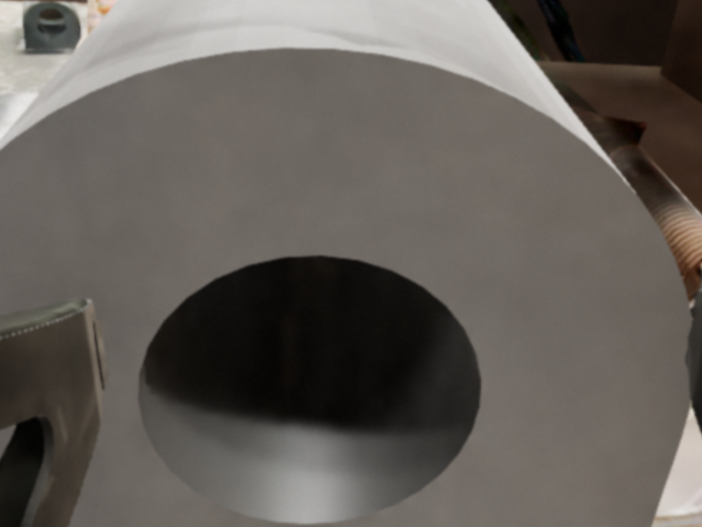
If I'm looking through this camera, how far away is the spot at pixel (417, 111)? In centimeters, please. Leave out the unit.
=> 14.7
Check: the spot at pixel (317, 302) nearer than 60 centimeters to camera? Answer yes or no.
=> Yes
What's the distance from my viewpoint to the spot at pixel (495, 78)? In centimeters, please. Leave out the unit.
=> 15.3
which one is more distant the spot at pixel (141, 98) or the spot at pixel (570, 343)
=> spot at pixel (570, 343)
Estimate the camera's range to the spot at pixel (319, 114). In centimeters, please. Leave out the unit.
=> 14.7
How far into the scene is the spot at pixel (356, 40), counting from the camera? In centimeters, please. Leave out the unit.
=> 14.7
